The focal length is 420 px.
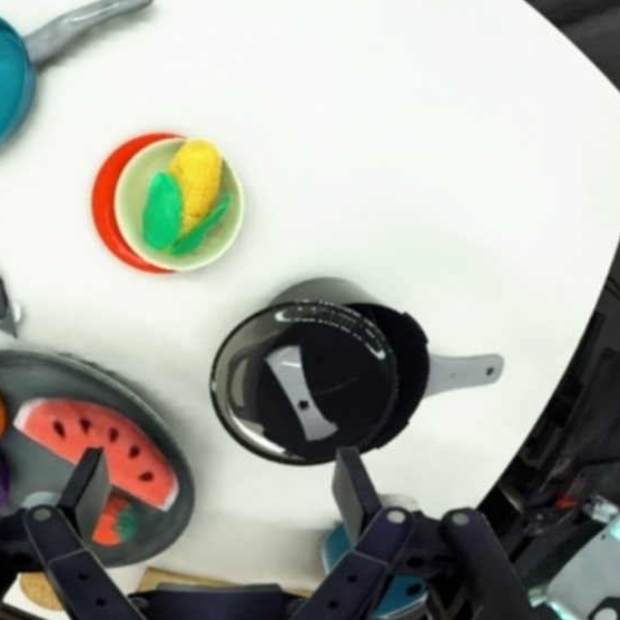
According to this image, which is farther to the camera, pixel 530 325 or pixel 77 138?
pixel 530 325

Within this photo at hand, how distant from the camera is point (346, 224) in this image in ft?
1.017

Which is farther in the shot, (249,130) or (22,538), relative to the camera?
(249,130)

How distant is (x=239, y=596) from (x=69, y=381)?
26.9cm

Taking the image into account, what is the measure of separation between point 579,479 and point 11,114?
27.14 inches

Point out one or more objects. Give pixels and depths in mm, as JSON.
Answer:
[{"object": "yellow corn", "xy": [183, 183], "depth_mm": 221}, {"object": "red watermelon slice", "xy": [134, 450], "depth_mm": 285}]

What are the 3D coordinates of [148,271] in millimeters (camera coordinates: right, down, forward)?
(-111, -25, 275)

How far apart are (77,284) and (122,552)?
0.272m

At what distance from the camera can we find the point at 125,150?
0.807 ft

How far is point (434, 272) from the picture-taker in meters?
0.341

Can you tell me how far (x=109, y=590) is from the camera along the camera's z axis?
0.073 metres

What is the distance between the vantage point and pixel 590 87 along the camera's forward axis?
33.1cm

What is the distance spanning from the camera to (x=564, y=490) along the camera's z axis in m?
0.436

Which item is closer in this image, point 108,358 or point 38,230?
point 38,230

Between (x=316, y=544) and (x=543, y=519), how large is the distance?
0.255m

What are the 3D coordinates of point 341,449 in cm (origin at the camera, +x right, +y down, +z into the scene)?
(1.3, 5.1, 15.1)

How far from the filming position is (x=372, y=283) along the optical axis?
13.00 inches

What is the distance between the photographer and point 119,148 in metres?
0.244
